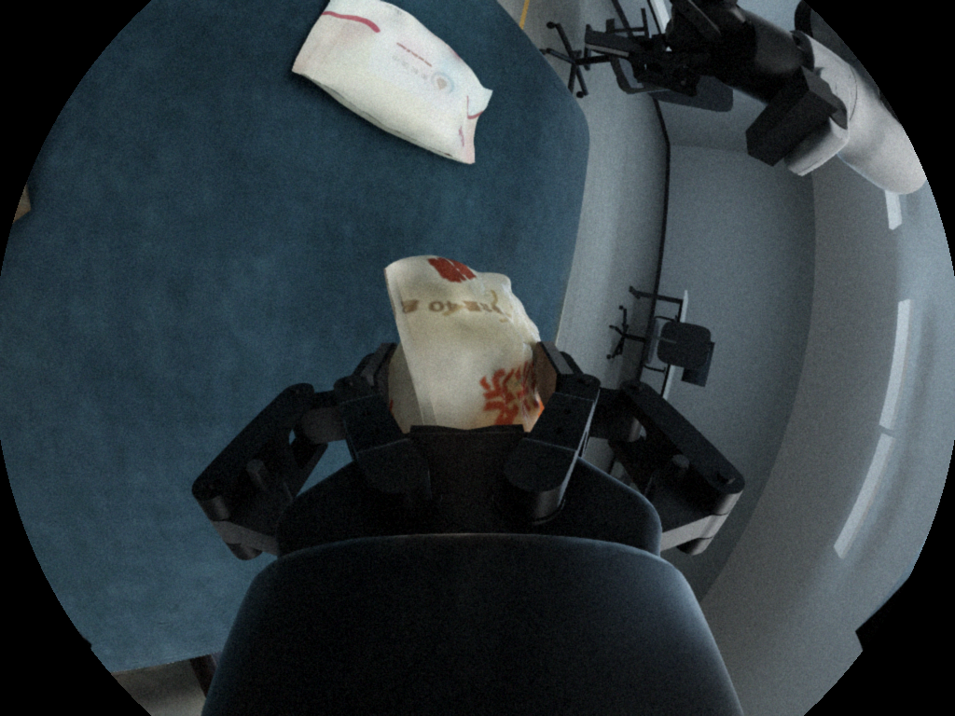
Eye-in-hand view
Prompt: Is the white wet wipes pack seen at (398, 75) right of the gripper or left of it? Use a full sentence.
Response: From the hand's current position, the white wet wipes pack seen at (398, 75) is to the left.

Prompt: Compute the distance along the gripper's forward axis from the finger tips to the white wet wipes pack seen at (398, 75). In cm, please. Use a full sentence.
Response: The axial distance from the jaws to the white wet wipes pack seen at (398, 75) is 9.1cm.

